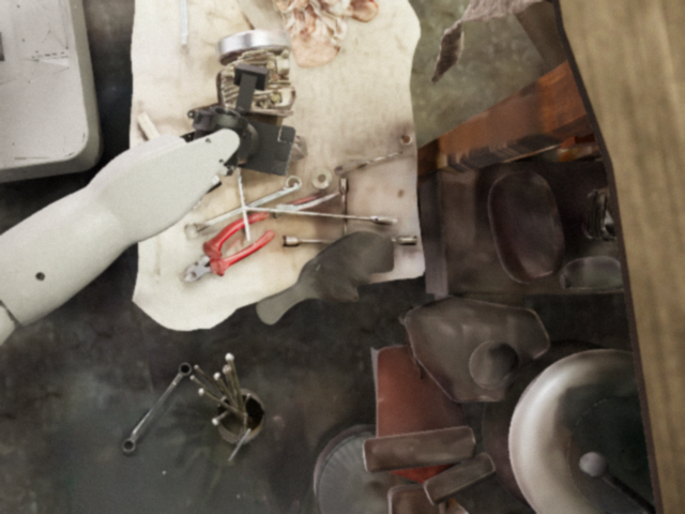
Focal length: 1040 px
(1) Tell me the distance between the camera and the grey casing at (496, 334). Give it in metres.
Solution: 1.89 m
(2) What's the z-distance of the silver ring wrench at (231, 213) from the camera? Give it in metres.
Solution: 1.78 m
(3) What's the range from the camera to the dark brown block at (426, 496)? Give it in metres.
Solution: 1.94 m
